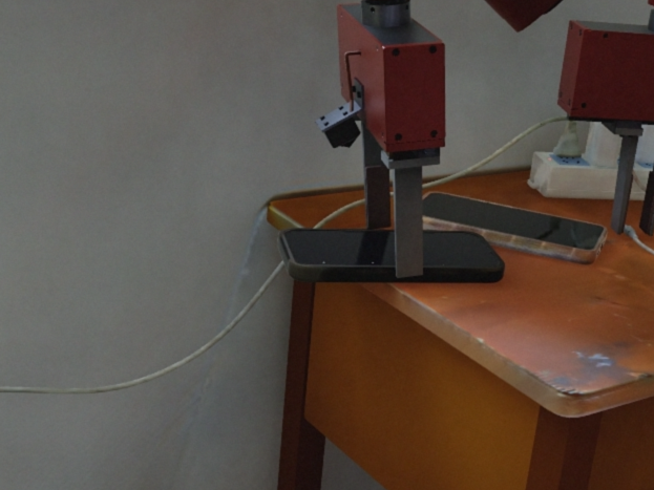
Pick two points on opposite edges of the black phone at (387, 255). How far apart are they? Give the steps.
Real size ≈ 17.7 cm
Opposite edges: (280, 254), (500, 257)
Apparent size = √((500 − 280)² + (257 − 254)²) = 220 px
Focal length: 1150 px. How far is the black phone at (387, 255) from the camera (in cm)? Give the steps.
Depth = focal length × real size ÷ apparent size = 1150 × 17.7 ÷ 220 = 92.5 cm
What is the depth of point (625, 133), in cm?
98.1
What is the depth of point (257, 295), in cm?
93.9
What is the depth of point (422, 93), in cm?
78.2
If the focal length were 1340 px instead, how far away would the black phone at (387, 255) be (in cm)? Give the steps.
Depth = focal length × real size ÷ apparent size = 1340 × 17.7 ÷ 220 = 107.8 cm
